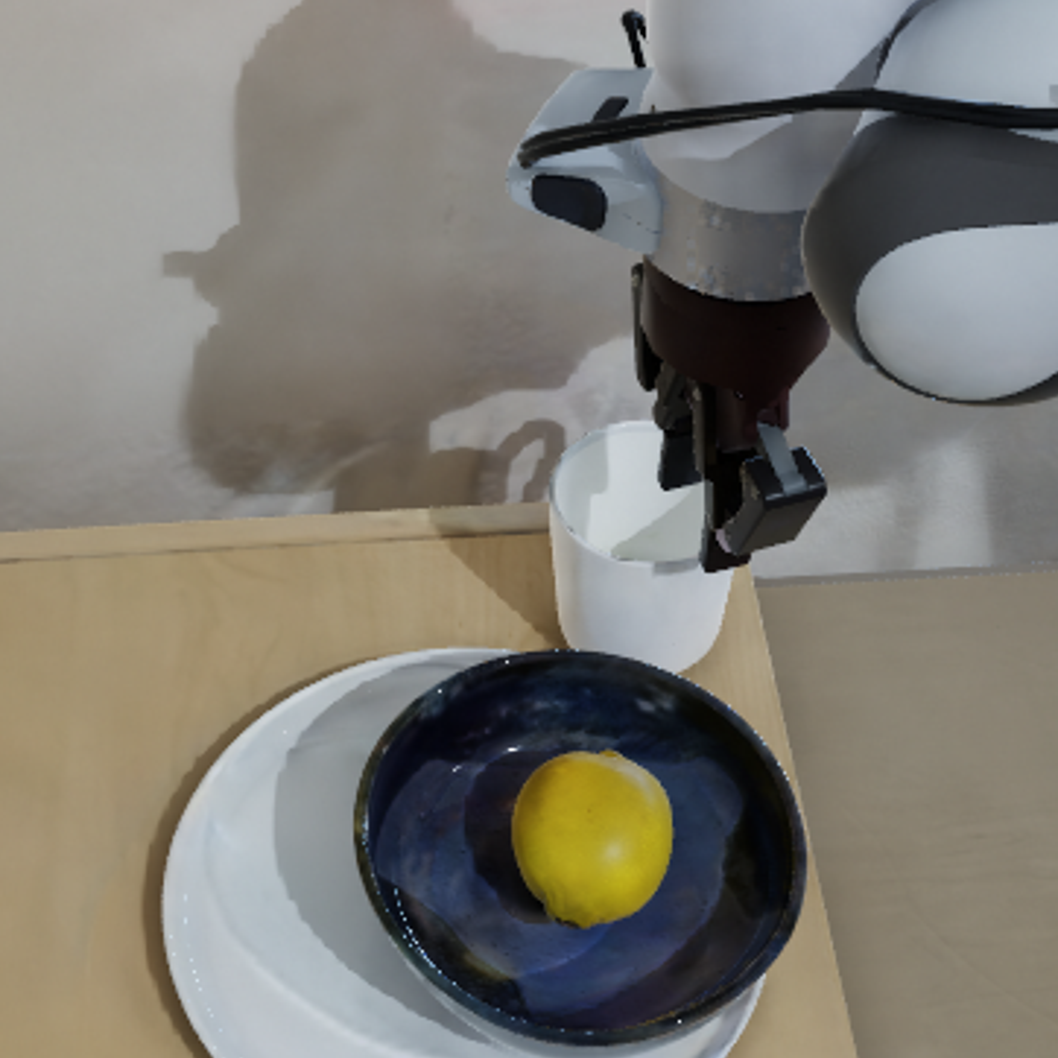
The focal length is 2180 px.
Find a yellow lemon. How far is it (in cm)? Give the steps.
Position in the image: (591, 854)
Edge pixels: (591, 754), (591, 926)
Size in pixels = 926 − 754 = 172 px
Actual size ≈ 7.1 cm
Depth = focal length × actual size ÷ size in pixels = 2180 × 7.1 ÷ 172 = 90.0 cm
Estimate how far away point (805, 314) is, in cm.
80.4
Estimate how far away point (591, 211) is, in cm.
79.6
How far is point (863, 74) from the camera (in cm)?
71.1
